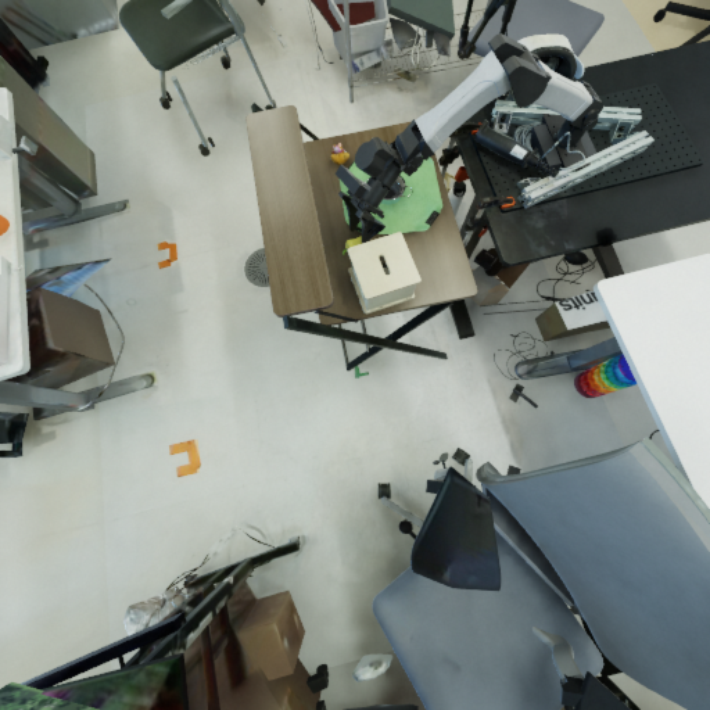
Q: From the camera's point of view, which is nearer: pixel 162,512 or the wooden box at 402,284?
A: The wooden box at 402,284 sits closer.
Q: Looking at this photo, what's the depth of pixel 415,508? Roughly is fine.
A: It's 1.4 m away.
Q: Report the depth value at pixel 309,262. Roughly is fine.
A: Somewhere near 0.8 m.
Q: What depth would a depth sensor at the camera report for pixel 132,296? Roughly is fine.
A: Depth: 1.8 m.
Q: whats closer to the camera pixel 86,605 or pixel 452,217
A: Pixel 452,217 is in front.
